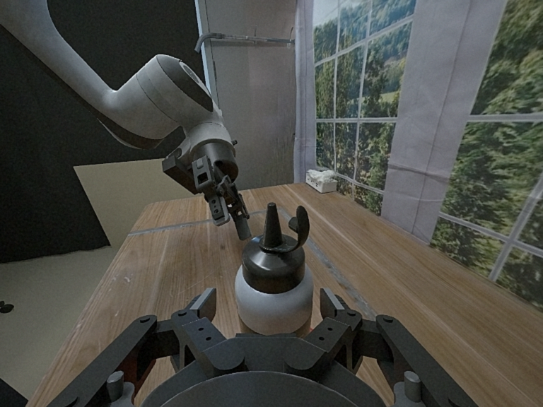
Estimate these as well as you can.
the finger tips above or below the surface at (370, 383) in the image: above
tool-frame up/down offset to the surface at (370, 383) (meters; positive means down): 0.14
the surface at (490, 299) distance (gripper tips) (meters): 0.43
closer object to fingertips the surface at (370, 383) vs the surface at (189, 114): surface at (370, 383)
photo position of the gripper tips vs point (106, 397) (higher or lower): higher
